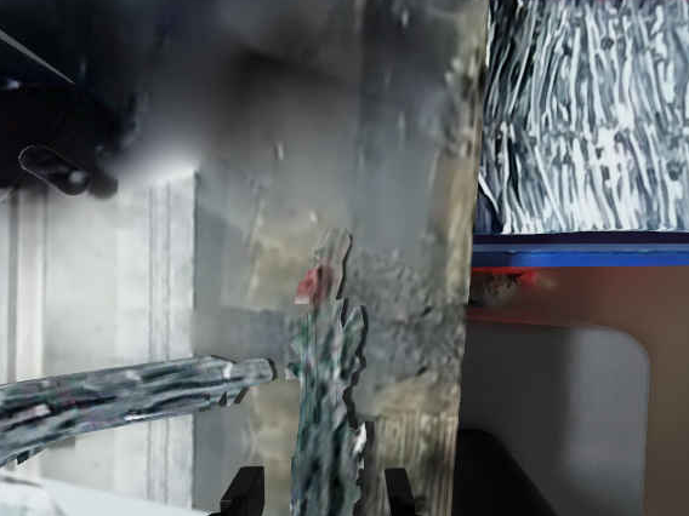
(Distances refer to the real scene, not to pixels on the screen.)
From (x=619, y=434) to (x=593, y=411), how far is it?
0.180 feet

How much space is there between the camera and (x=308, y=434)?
13.2 cm

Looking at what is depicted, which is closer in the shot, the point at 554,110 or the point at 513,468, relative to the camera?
the point at 554,110

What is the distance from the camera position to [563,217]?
0.250m

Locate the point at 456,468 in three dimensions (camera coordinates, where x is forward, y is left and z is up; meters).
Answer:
(0.424, -0.160, -0.297)

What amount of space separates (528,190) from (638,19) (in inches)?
7.35

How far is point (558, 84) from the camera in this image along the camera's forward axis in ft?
0.856

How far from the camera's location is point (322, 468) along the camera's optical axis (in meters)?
0.131

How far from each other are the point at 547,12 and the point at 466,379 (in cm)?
47.4

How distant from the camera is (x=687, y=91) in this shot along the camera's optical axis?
25.5cm

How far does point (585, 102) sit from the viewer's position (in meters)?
0.264

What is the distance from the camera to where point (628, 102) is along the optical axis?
0.852 ft

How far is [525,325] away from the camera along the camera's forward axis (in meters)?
0.496

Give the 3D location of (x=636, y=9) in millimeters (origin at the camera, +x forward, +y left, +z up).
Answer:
(258, -260, 221)

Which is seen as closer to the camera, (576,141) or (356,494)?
(356,494)

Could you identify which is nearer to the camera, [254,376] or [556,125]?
[254,376]
